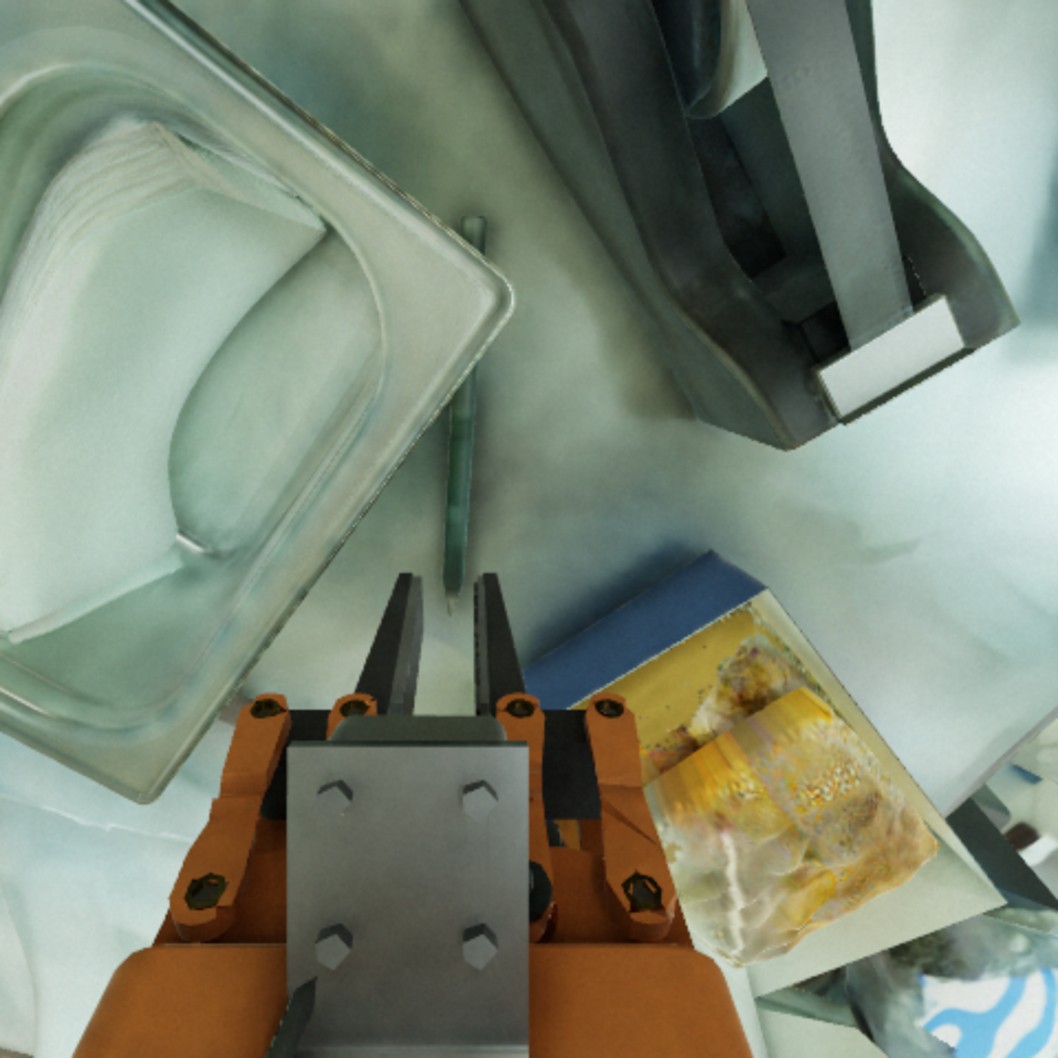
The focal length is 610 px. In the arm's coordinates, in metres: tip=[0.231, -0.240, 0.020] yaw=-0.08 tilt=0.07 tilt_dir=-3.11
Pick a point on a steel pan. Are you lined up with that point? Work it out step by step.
Steel pan: pixel (247, 503)
Spot straight below the gripper: (456, 561)
Offset right in the picture ≈ -0.080 m
Offset up in the picture ≈ 0.019 m
Picture right, in the arm's axes = (cos(yaw), sin(yaw)) = (cos(-0.08), sin(-0.08)) = (0.997, -0.080)
Picture up, in the arm's axes = (-sin(yaw), cos(yaw)) = (0.080, 0.997)
Move = offset right × picture right + offset up × picture up = -0.080 × (0.997, -0.080) + 0.019 × (0.080, 0.997) = (-0.078, 0.025) m
Target = tip + move = (0.231, -0.240) + (-0.078, 0.025) = (0.153, -0.215) m
Distance to move = √((-0.078)² + 0.025²) = 0.082 m
Lined up (within 0.02 m)? 0.082 ≥ 0.02, so no
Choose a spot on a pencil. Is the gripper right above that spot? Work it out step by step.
Pencil: pixel (457, 483)
Spot straight below the gripper: (456, 561)
Offset right in the picture ≈ 0.001 m
Offset up in the picture ≈ 0.031 m
Picture right, in the arm's axes = (cos(yaw), sin(yaw)) = (cos(-0.08), sin(-0.08)) = (0.997, -0.080)
Picture up, in the arm's axes = (-sin(yaw), cos(yaw)) = (0.080, 0.997)
Move = offset right × picture right + offset up × picture up = 0.001 × (0.997, -0.080) + 0.031 × (0.080, 0.997) = (0.003, 0.031) m
Target = tip + move = (0.231, -0.240) + (0.003, 0.031) = (0.234, -0.209) m
Distance to move = √(0.003² + 0.031²) = 0.031 m
Lined up (within 0.02 m)? 0.031 ≥ 0.02, so no
